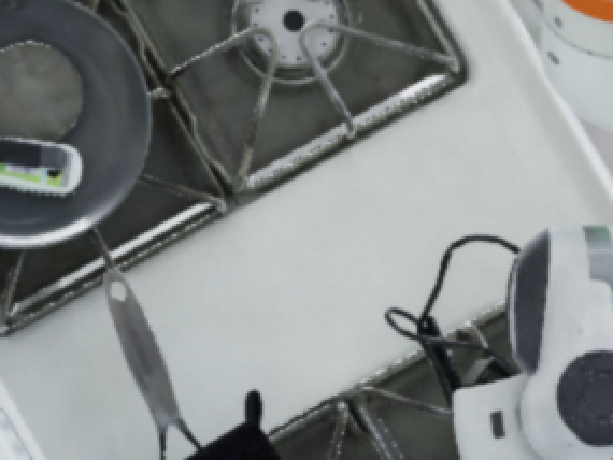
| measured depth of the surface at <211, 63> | 4.50 metres. |
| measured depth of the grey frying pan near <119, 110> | 4.42 metres. |
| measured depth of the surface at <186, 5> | 4.51 metres. |
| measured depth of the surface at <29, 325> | 4.44 metres. |
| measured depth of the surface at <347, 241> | 4.47 metres. |
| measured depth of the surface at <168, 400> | 4.30 metres. |
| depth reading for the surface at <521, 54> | 4.50 metres. |
